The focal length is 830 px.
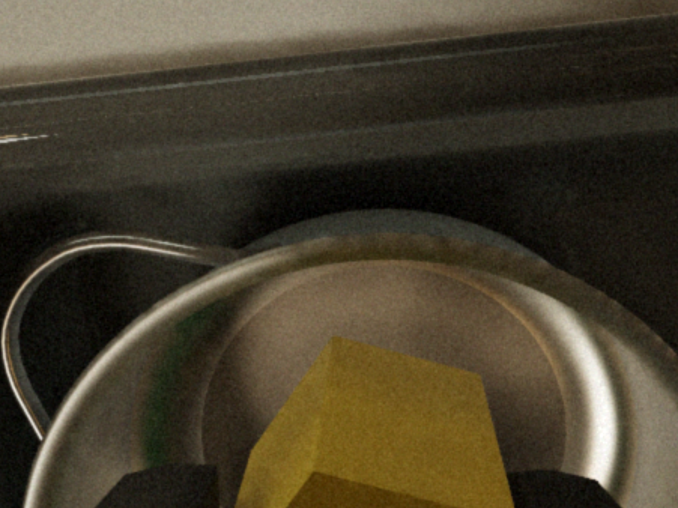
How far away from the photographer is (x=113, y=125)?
108mm

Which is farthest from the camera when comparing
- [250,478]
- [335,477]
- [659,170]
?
[659,170]

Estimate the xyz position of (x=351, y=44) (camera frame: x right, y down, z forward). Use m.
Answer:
(0.002, -0.028, 0.110)

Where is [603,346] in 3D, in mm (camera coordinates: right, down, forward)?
(57, 20, 176)

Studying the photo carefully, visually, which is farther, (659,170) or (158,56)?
(659,170)

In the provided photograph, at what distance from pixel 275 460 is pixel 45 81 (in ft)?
0.196

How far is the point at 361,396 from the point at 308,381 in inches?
0.61

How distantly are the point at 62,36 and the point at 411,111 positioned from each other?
0.047 m

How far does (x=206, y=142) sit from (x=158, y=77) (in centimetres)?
1.0

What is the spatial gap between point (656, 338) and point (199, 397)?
103 millimetres

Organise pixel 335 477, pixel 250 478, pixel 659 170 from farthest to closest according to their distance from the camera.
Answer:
pixel 659 170, pixel 250 478, pixel 335 477

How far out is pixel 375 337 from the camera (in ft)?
0.596

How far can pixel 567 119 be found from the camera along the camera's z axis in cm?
12.2

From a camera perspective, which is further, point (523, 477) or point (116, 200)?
point (116, 200)

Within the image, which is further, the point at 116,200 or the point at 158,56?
the point at 116,200

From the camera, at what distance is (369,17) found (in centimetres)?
10.9

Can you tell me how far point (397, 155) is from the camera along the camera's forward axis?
155mm

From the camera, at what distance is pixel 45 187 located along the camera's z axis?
0.147 meters

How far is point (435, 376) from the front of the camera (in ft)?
0.419

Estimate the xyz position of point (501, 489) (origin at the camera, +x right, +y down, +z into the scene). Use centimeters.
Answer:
(2.0, 2.9, 10.1)

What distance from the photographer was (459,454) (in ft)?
0.350

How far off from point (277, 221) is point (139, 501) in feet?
0.271

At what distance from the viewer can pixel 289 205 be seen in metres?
0.173
